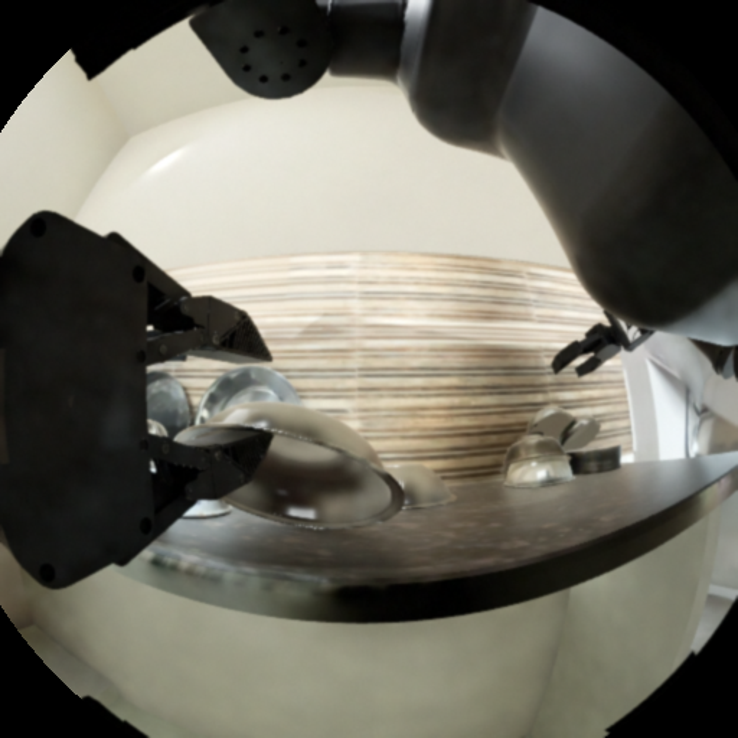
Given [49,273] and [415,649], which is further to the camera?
[415,649]

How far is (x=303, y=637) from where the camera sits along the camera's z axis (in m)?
0.519

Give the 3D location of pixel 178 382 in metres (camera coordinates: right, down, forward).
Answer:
(-0.488, 0.035, 0.665)

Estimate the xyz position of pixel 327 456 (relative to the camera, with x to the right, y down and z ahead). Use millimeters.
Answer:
(-39, 83, 279)

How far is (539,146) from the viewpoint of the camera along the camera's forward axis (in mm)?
85

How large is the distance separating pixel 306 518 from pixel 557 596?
0.776m

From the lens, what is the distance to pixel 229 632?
1.677 ft

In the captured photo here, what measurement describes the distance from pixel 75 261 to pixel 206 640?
96.2 centimetres

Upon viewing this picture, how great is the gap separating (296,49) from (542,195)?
0.201 m

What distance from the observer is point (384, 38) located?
0.131 meters

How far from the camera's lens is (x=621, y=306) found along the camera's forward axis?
78 millimetres

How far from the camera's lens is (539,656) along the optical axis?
1.567ft

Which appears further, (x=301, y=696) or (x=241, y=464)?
(x=301, y=696)

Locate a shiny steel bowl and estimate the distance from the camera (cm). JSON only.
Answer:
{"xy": [558, 466], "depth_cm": 46.7}

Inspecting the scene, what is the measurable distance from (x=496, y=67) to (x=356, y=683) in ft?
3.443

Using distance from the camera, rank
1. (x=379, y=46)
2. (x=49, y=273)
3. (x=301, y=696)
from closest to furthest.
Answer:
(x=49, y=273) → (x=379, y=46) → (x=301, y=696)

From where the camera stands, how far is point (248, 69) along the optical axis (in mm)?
136

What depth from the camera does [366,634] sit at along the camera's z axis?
1.727 feet
